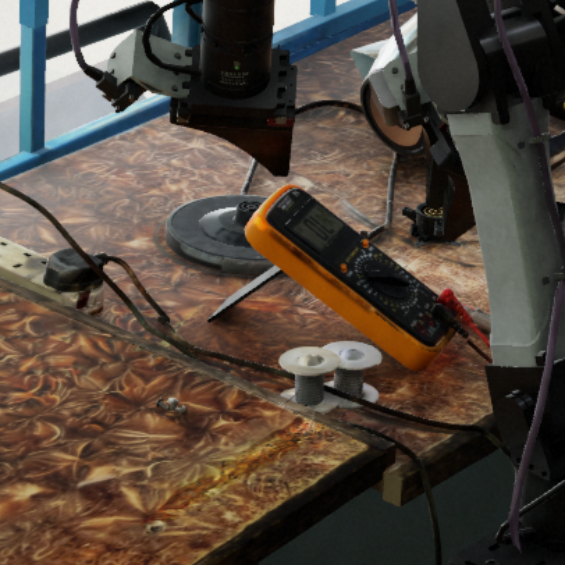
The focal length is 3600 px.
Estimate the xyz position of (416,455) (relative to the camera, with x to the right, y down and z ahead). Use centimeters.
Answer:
(10.6, 13.7, 284.5)

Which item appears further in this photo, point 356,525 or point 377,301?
point 356,525

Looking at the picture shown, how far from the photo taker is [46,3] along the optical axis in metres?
3.284

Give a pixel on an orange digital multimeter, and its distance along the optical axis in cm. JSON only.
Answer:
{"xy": [326, 263], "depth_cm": 298.2}

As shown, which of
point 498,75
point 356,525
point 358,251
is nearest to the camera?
point 498,75

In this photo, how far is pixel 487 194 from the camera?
104.96 inches

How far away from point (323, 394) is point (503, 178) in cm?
34.9

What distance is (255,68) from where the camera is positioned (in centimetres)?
287.0

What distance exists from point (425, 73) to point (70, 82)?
1.571 metres

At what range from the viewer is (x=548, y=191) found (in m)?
2.657

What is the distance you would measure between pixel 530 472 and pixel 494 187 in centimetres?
22.0

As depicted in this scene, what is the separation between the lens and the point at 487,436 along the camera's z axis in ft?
9.525

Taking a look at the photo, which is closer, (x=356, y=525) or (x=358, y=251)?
(x=358, y=251)

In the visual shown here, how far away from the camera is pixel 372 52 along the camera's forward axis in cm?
339.4

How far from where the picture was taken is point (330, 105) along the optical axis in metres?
3.499

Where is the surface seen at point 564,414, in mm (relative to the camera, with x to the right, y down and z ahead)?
(209, 98, 2675)

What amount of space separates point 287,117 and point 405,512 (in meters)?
1.219

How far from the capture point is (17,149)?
4.139m

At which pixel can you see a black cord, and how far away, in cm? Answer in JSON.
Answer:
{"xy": [164, 320], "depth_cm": 304.3}
